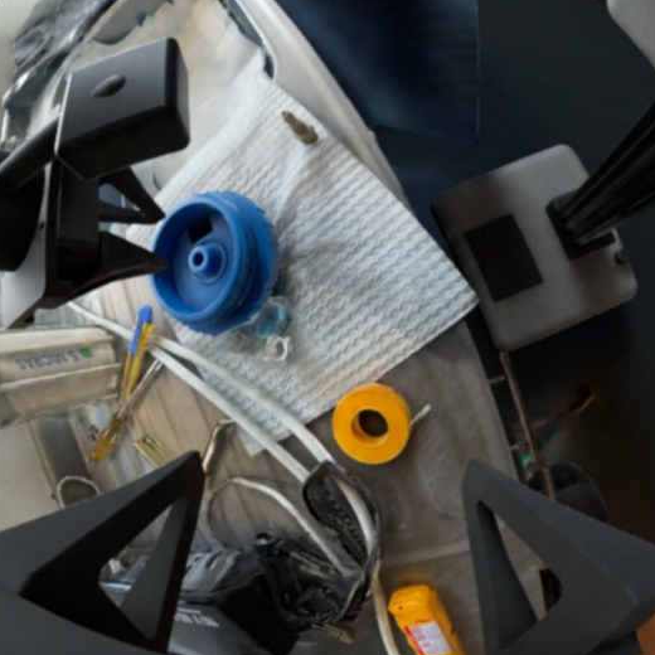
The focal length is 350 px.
Find which of the crumpled plastic sheet located at (49, 61) and the orange tape roll located at (370, 454) lies farther from the camera. Answer: The crumpled plastic sheet is the more distant one.
Estimate depth: the blue filter housing cap located at (209, 262). (in m) Answer: 0.237 m or so.
Which is closest to the camera between pixel (294, 287) and pixel (446, 224)? Answer: Pretty sure it's pixel (294, 287).
Give the depth of pixel (347, 355) relative to the camera. (in m) Answer: Close to 0.244 m.
How far does the camera sit from pixel (252, 596)? (in m) Answer: Its depth is about 0.240 m.
